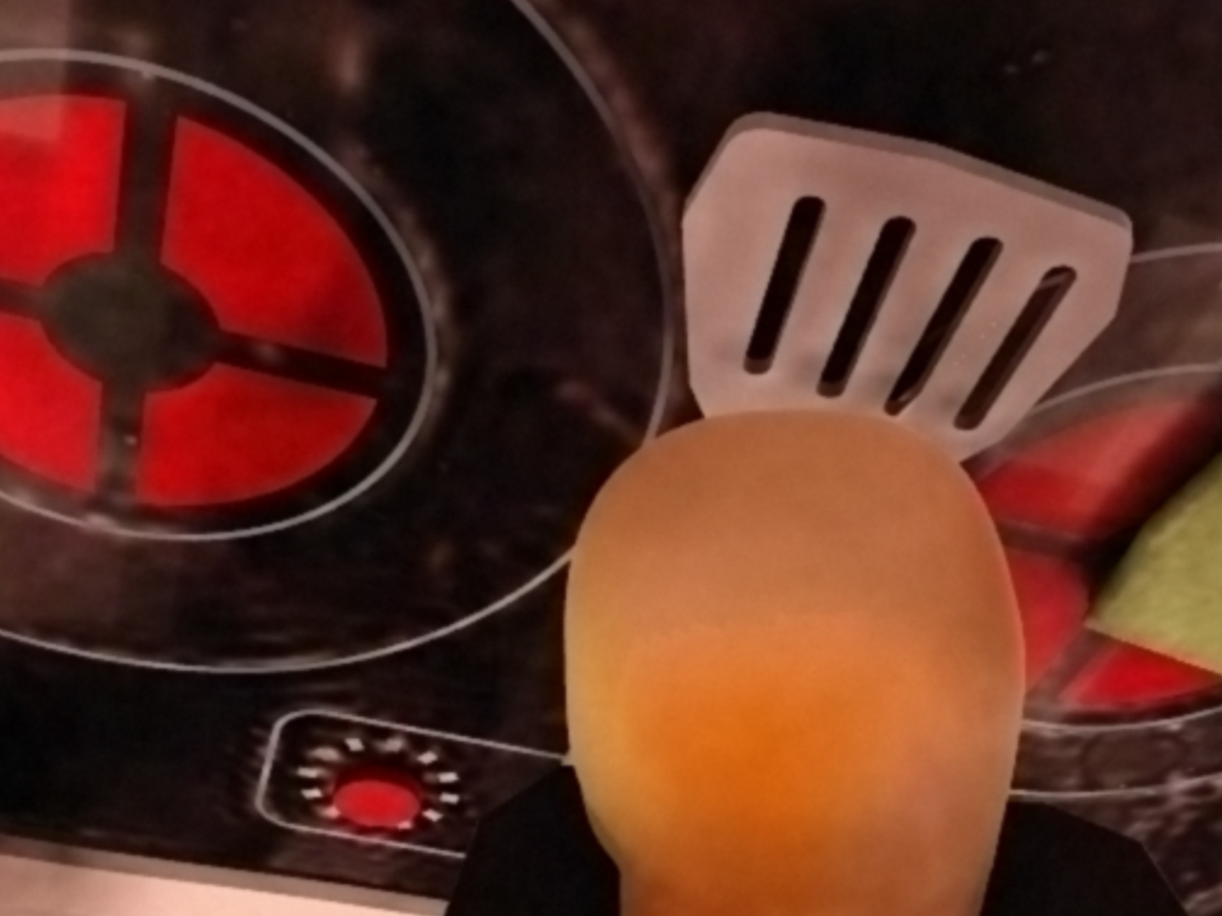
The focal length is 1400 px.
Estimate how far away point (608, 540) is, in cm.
8.4
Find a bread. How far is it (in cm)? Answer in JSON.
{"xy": [734, 608], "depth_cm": 7.7}
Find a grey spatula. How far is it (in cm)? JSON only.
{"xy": [737, 261], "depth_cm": 12.0}
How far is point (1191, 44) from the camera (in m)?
0.12
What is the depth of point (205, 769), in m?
0.19
